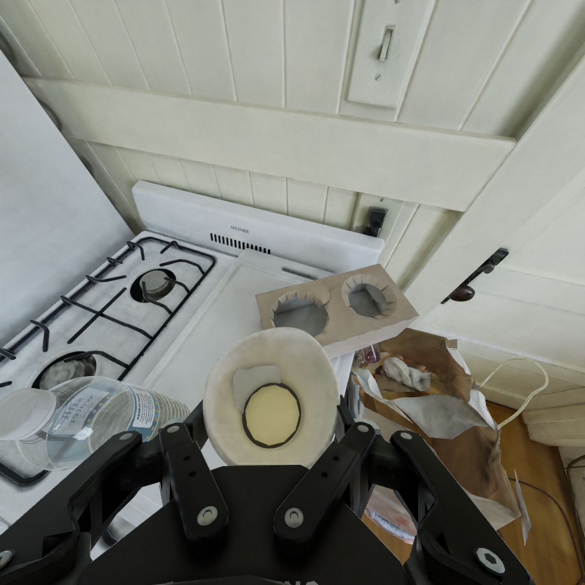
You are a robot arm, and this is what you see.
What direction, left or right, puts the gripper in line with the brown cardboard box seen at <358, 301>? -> right
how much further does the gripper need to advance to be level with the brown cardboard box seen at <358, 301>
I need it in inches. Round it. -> roughly 10 in
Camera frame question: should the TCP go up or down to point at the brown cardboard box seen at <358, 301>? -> up
